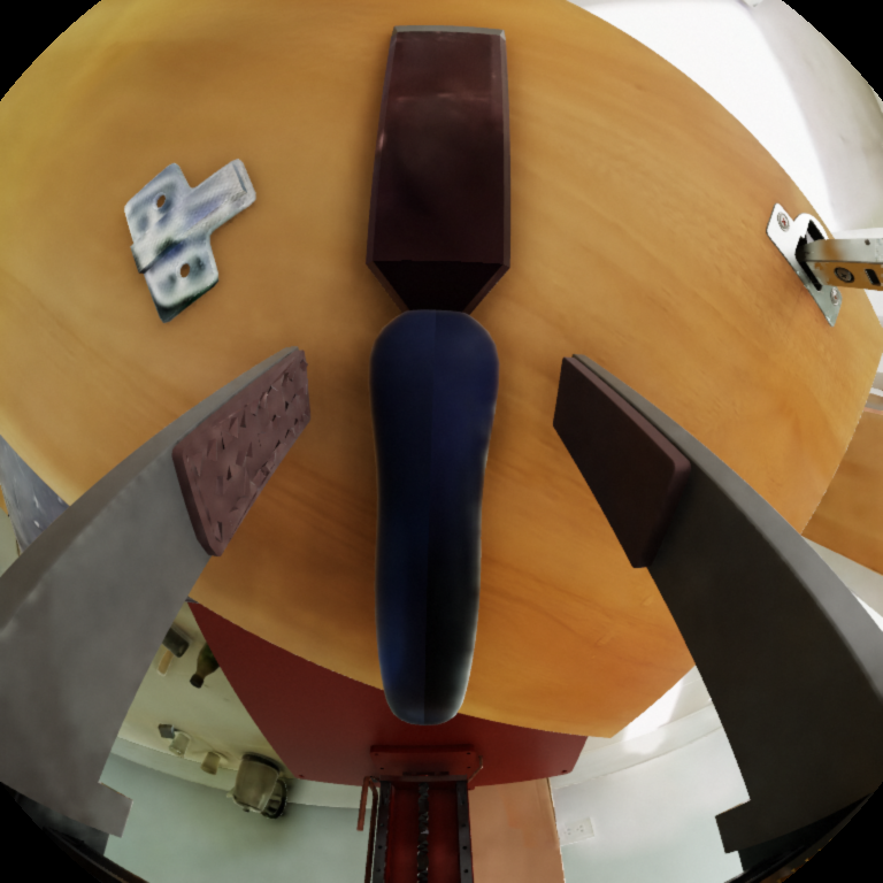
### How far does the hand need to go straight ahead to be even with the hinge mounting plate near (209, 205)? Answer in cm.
2.3 cm from the fingertips.

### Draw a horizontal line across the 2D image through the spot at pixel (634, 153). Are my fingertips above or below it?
The fingertips appear below the spot at pixel (634, 153) in the 2D image.

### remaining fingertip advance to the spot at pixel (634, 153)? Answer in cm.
About 3.4 cm along the axis.

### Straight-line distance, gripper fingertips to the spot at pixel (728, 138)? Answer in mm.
It measures 155 mm.

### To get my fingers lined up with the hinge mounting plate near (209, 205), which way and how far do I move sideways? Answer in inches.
Estimate: 2.8 in to the left.

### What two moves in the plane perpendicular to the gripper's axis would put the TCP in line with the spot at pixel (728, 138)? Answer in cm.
Move the gripper 11.4 cm to the right and 9.7 cm up.

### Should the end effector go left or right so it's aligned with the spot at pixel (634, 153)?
Right, that's it.

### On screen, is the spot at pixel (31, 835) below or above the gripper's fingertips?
In the picture, the spot at pixel (31, 835) is below the gripper's fingertips.

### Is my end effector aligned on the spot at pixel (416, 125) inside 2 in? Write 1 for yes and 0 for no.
0

